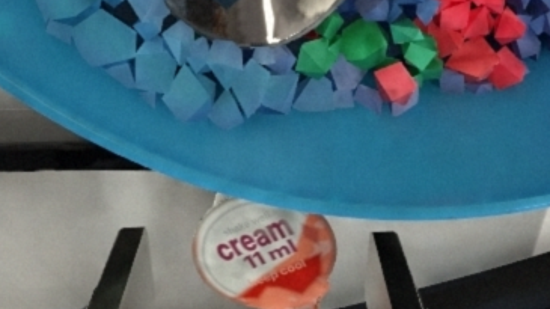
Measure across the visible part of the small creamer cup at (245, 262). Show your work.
Physical span ≈ 3.4 cm
Edge pixels: (191, 251), (326, 279)
Span in the image = √((326 − 191)² + (279 − 251)²) = 138 px
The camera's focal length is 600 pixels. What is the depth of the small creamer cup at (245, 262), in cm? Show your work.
Depth = focal length × physical span / span in the image = 600 × 3.4 / 138 = 14.8 cm
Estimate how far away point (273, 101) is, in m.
0.096
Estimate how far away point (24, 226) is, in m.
0.173
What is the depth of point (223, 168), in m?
0.089
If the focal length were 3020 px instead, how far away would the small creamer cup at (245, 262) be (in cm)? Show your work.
Depth = focal length × physical span / span in the image = 3020 × 3.4 / 138 = 74.4 cm
